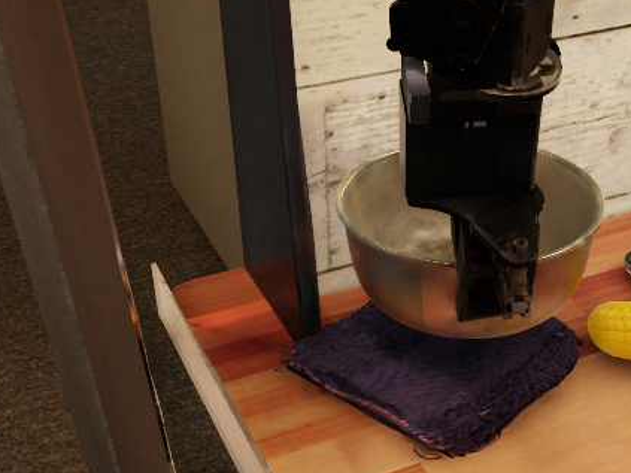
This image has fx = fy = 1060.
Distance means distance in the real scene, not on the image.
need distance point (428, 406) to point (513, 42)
18.9 centimeters
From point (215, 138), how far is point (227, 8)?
89.3 centimeters
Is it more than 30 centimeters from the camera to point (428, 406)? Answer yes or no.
Yes
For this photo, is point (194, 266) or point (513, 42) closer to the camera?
Point (513, 42)
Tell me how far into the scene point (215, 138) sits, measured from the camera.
139.1 centimeters
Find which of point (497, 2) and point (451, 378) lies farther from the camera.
Point (451, 378)
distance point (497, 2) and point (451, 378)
20.6 centimeters
